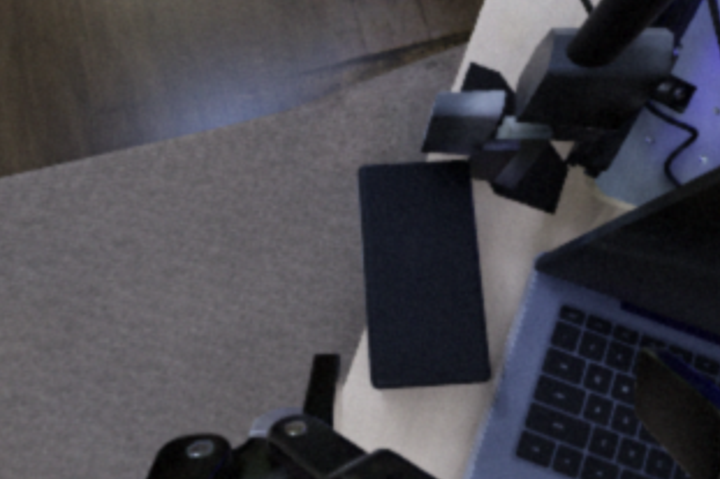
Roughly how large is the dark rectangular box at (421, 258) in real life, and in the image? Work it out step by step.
Physical size ≈ 14.2 cm
Edge pixels: (415, 162), (430, 386)
Size in the image = sqrt((430 - 415)^2 + (386 - 162)^2) = 225 px
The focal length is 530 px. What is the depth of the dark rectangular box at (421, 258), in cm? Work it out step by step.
Depth = focal length * physical size / size in the image = 530 * 14.2 / 225 = 33.4 cm
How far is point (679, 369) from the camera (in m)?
0.138
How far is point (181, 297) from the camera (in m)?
1.109
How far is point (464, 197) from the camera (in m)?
0.345
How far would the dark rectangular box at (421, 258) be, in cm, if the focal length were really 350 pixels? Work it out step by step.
Depth = focal length * physical size / size in the image = 350 * 14.2 / 225 = 22.1 cm
